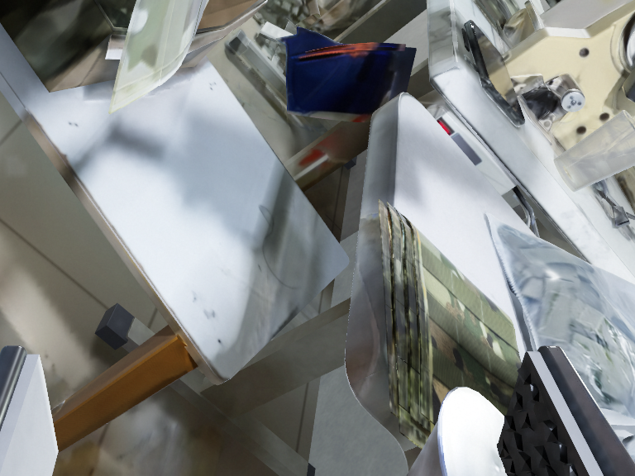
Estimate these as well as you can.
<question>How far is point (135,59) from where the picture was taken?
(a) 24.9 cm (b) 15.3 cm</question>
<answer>a</answer>
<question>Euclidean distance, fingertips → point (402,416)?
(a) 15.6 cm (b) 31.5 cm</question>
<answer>b</answer>
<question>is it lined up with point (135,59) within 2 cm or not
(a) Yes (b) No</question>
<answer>b</answer>
